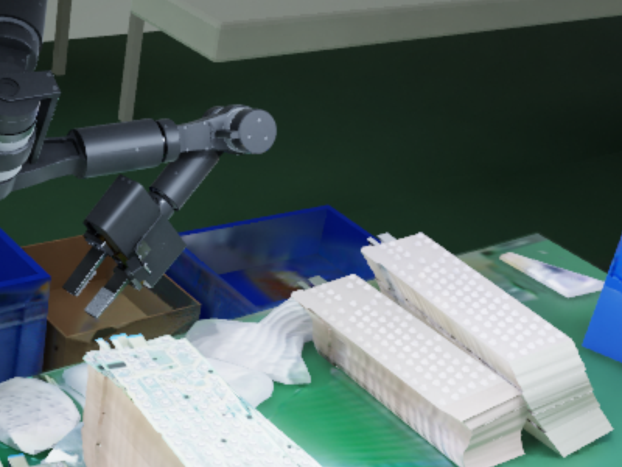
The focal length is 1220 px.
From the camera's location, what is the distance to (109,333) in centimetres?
284.0

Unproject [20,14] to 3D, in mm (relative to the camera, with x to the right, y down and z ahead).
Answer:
(-331, -249, 1383)

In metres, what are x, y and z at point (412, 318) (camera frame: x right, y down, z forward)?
(0.155, 0.130, 1.873)

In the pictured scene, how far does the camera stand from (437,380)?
172.4 centimetres

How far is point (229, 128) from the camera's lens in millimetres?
1521

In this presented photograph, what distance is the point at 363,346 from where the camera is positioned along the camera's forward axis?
180.0 centimetres

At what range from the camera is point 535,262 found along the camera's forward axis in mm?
2447

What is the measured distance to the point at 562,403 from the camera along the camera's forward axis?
71.97 inches

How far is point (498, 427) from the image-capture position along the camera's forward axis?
1.777m

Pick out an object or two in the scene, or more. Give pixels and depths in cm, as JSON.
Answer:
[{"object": "white keypad sheet", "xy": [174, 388], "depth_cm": 144.4}]

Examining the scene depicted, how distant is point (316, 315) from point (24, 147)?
27.76 inches

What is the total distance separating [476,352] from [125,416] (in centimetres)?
60.2

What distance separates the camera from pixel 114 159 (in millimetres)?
1434

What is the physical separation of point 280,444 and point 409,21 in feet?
1.871

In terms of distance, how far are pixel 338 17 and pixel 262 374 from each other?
101.7cm
